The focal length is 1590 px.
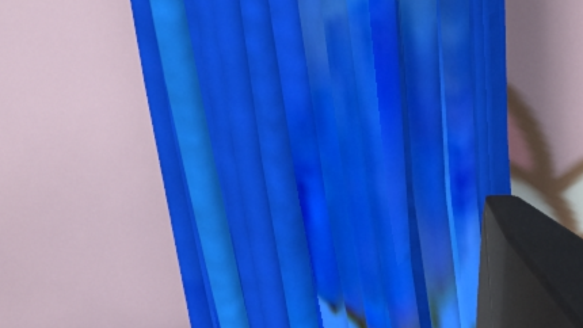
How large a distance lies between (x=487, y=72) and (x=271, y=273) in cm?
5.2

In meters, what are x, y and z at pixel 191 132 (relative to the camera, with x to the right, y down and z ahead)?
(-0.014, -0.005, 0.232)

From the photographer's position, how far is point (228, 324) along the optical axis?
265 millimetres

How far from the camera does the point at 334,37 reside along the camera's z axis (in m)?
0.21

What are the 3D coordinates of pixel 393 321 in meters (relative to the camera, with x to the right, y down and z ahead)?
(0.016, 0.025, 0.255)

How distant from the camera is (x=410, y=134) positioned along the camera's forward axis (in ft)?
0.74

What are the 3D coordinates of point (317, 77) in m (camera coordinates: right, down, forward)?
(0.004, -0.012, 0.216)

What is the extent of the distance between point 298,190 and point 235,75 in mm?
22

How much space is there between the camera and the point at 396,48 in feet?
0.69

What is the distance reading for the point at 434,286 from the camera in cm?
25.2

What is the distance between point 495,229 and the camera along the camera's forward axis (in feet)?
0.40

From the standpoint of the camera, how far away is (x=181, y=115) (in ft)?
0.75

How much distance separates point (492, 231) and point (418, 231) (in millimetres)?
121

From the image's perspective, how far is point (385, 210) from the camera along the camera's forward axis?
9.19 inches

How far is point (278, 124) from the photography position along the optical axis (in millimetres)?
227

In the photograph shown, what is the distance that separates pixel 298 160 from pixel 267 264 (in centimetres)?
3.0
